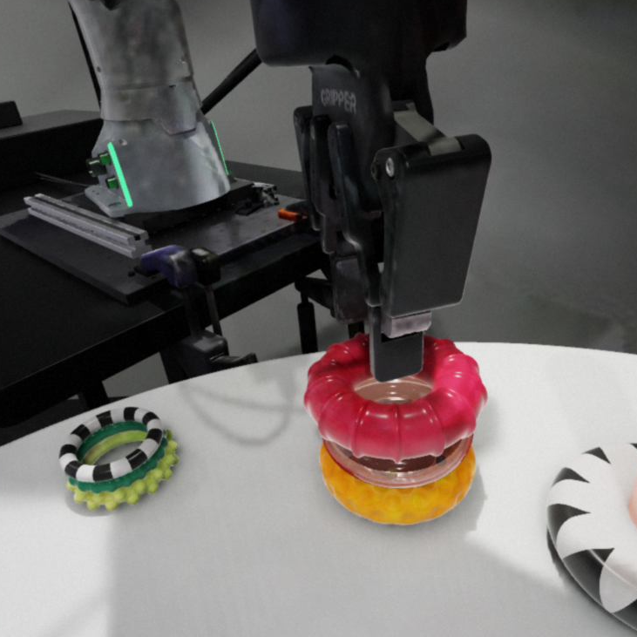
> The surface at (x=268, y=437) is how far from the small striped ring at (x=105, y=475)? (Unit: centimeters) Reply in plain English.
The surface at (x=268, y=437) lies at a distance from the small striped ring at (x=105, y=475) of about 10.1 cm.
> Now determine: the lime green ring at (x=152, y=486) or the red ring at (x=443, y=412), which is farther from the camera? Reply in plain English.
For the lime green ring at (x=152, y=486) versus the red ring at (x=443, y=412), the deeper object is the lime green ring.
> how about the small green ring at (x=125, y=483), is it farther than 70 cm from the camera
No.
